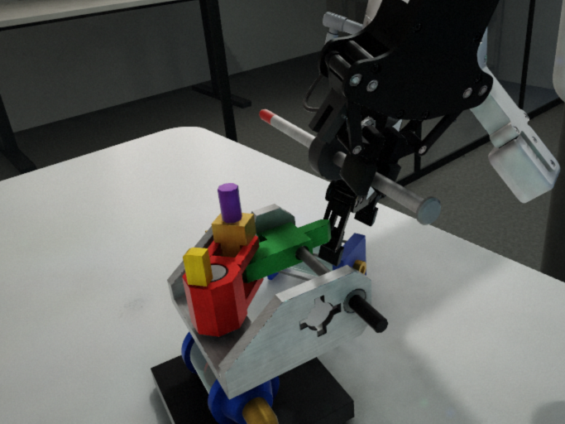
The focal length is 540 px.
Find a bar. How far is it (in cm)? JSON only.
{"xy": [359, 304], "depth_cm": 32.7}
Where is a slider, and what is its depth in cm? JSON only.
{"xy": [243, 231], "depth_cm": 35.7}
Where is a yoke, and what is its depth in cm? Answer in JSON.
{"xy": [227, 305], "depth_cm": 33.2}
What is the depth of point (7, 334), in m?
0.479
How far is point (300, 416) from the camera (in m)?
0.359
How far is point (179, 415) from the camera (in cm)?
36.7
